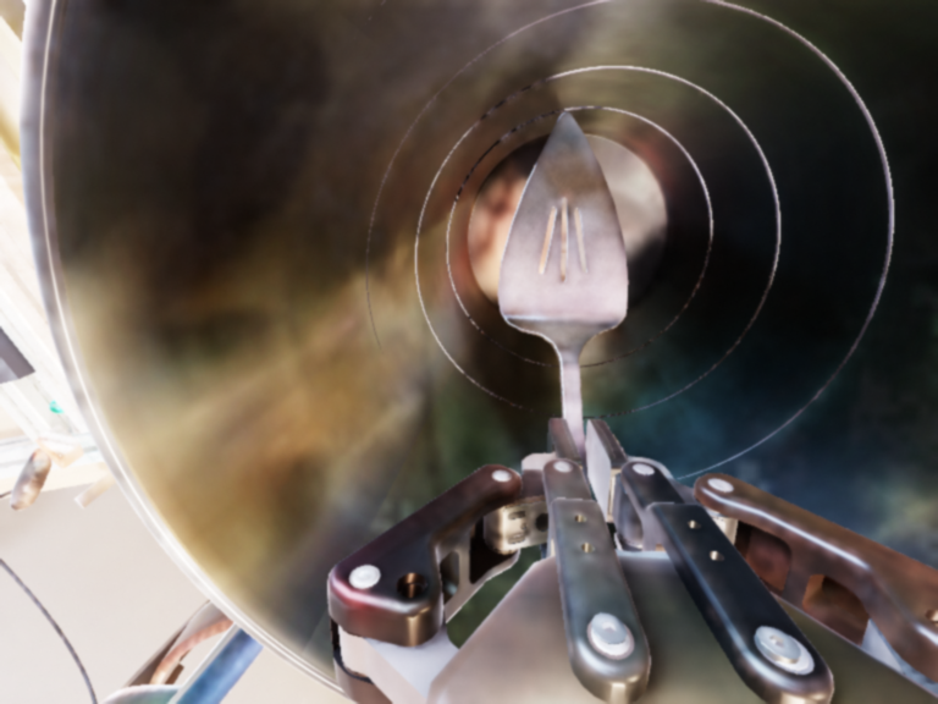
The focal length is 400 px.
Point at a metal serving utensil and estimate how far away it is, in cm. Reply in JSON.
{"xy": [570, 174], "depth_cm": 19.5}
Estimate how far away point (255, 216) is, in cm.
11.7
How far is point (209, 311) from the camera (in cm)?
11.4
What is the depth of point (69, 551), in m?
1.11
